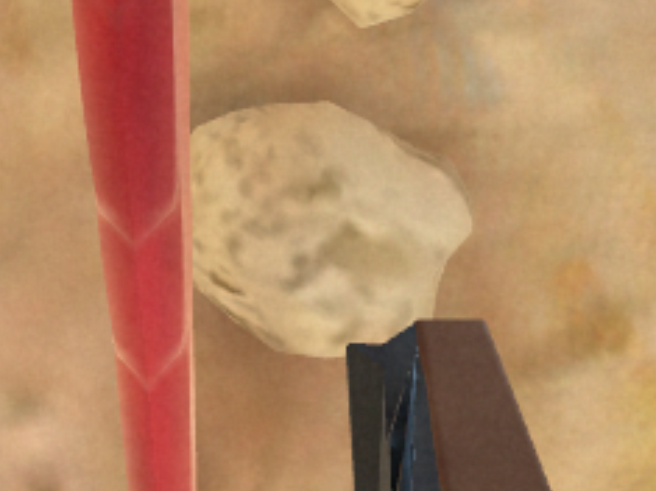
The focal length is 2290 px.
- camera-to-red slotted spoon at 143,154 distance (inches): 5.6
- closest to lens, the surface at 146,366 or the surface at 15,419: surface at 146,366
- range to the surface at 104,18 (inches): 5.1
